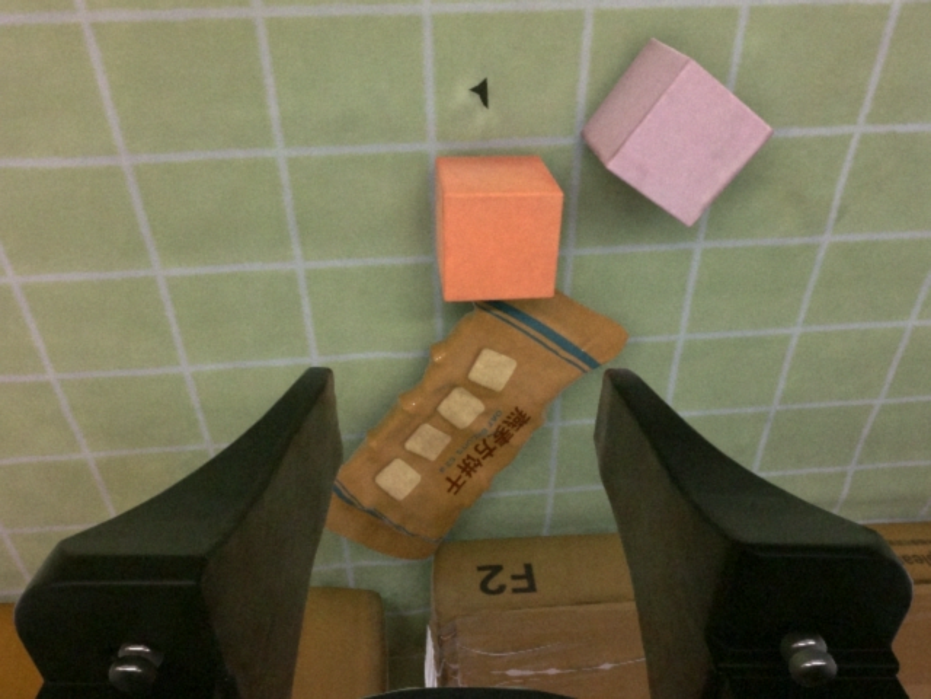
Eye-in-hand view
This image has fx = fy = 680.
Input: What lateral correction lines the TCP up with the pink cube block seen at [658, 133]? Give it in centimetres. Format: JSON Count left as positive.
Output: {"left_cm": -5.2}
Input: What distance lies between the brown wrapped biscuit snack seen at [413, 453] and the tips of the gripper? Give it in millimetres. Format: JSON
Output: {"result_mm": 122}
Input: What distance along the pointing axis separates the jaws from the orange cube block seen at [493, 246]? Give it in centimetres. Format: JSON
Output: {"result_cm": 6.4}
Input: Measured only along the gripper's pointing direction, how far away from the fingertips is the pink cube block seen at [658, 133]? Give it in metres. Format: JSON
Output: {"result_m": 0.068}
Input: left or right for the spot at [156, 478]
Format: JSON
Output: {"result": "left"}
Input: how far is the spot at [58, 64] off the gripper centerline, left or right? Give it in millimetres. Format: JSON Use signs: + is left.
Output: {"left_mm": 117}
